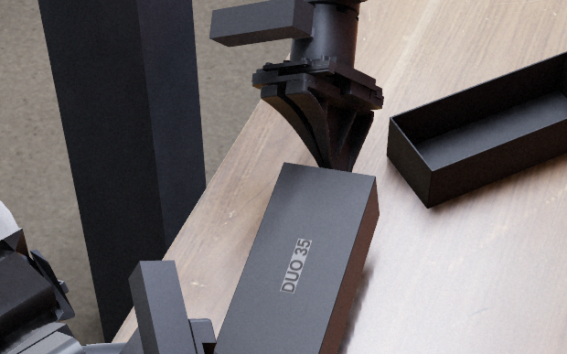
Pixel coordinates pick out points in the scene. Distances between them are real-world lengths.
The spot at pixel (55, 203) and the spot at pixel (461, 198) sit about 128.7 cm from each other.
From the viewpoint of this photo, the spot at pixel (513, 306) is 108.1 cm away.
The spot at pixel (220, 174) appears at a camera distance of 118.6 cm.
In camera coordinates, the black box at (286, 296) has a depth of 99.0 cm.
